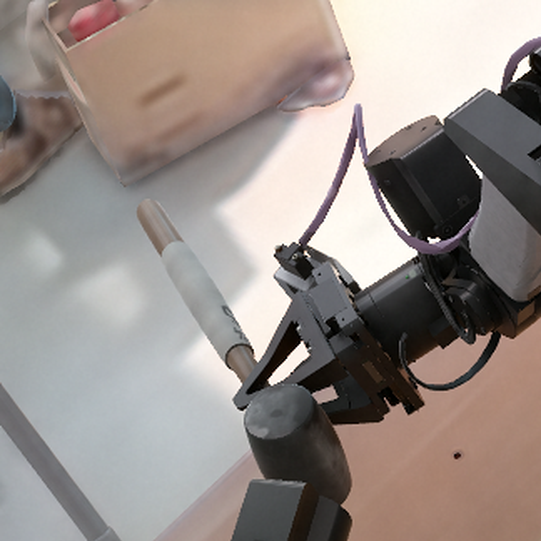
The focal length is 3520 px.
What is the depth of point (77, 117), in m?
3.868
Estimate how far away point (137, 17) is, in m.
3.679
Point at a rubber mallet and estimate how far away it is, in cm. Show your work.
Position in the image: (279, 426)
Endpoints: (258, 465), (333, 427)
Apparent size = √((333 − 258)² + (465 − 427)²) = 84 px
Actual size ≈ 5.3 cm
Depth = focal length × actual size ÷ apparent size = 3520 × 5.3 ÷ 84 = 222.1 cm
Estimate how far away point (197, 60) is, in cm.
373.5
